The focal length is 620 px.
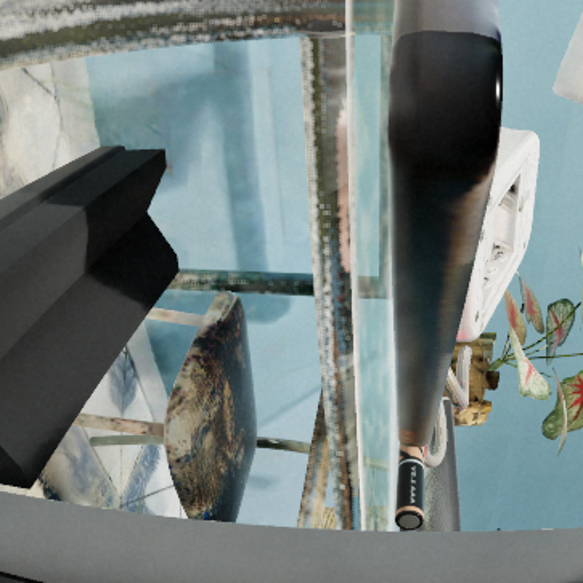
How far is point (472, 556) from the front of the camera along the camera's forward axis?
0.078ft

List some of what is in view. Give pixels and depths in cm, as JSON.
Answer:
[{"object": "chair", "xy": [198, 423], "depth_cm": 92.4}, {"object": "copper top battery", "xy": [407, 464], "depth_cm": 22.7}, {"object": "black phone", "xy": [423, 119], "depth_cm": 5.3}]

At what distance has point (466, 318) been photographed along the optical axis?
309 mm

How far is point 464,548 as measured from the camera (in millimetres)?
24

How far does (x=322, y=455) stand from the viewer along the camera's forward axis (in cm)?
82.1

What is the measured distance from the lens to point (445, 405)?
1.422 ft

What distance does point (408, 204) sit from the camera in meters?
0.063

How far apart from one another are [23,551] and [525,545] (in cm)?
2.3

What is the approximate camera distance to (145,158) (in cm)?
9.2

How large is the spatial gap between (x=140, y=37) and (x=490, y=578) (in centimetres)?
32.0

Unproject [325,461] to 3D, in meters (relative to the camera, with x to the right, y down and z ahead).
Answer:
(0.041, 0.229, 0.815)

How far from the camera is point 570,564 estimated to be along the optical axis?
0.89 inches

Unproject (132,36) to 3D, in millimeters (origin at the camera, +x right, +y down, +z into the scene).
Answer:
(-86, -129, 295)
